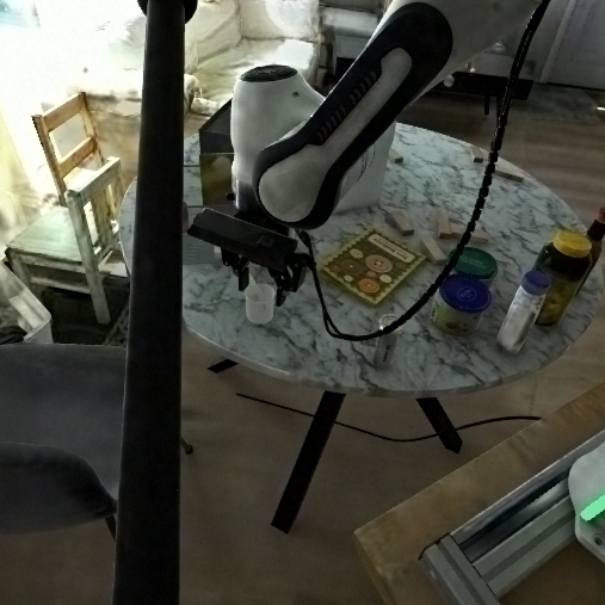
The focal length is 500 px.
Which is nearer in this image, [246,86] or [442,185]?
[246,86]

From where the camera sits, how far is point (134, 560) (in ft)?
0.569

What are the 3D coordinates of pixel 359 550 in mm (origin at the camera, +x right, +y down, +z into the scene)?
(71, 298, 611)

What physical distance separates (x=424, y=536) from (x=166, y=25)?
1.950 ft

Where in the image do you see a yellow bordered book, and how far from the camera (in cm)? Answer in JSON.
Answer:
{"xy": [375, 258], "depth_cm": 95.2}

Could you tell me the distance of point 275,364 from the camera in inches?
29.92

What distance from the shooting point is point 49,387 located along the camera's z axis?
3.465ft

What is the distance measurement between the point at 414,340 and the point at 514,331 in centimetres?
15.7

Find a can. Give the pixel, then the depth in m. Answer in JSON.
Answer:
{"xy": [449, 323], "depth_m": 0.817}

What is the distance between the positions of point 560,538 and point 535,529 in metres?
0.029

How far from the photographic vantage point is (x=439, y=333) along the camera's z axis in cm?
83.1

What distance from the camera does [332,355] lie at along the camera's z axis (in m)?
0.781

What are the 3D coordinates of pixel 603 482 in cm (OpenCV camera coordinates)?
(34.1, 20.2, 55.5)

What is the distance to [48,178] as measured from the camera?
6.488ft

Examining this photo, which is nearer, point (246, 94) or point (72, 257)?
point (246, 94)

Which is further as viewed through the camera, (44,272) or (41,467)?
(44,272)

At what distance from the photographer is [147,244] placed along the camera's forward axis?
0.732ft

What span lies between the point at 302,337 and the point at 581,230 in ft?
2.424

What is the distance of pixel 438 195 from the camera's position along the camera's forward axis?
3.865 ft
